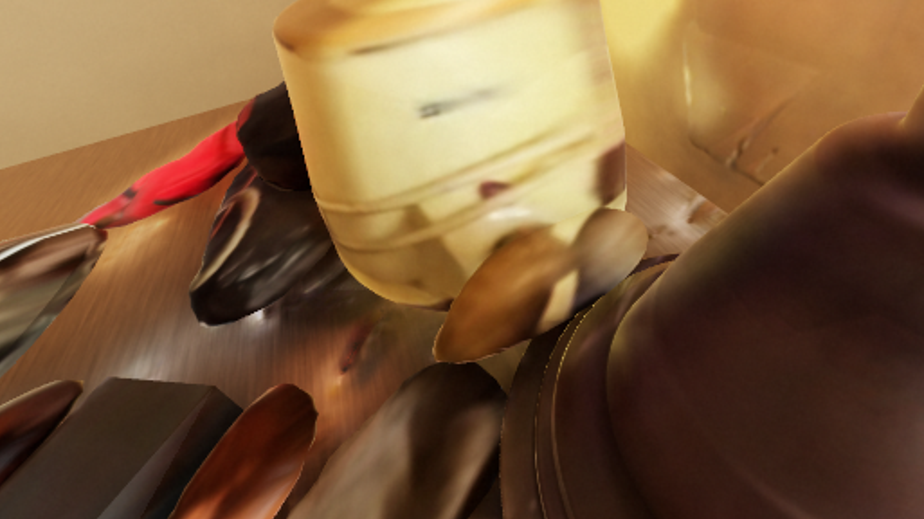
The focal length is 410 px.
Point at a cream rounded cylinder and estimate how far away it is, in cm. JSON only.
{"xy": [485, 209], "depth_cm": 19.8}
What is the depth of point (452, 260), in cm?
21.2
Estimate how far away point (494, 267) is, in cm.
19.4
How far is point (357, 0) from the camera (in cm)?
21.4
